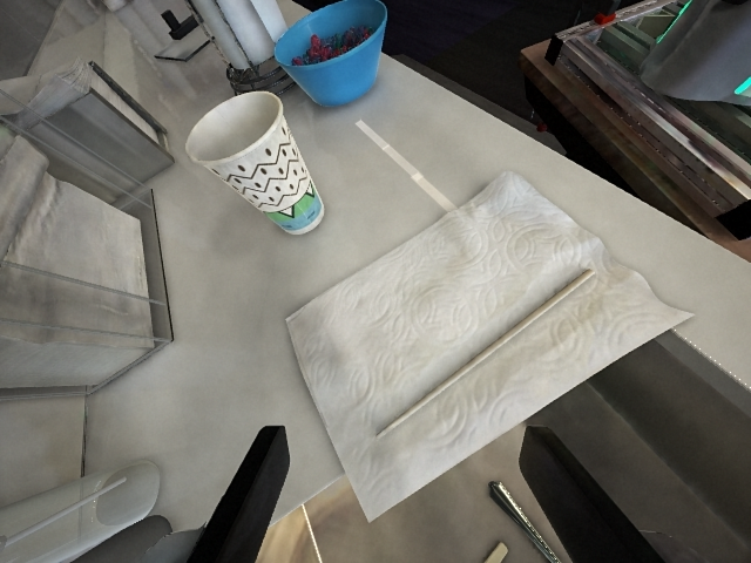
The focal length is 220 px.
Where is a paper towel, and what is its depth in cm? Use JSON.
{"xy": [442, 299], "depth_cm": 20.0}
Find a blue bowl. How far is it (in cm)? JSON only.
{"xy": [352, 70], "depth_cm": 30.8}
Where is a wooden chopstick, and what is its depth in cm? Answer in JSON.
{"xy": [455, 378], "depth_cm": 17.3}
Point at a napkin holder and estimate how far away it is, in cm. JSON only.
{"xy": [119, 141], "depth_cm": 34.4}
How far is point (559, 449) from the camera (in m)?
0.07
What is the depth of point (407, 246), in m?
0.23
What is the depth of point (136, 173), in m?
0.38
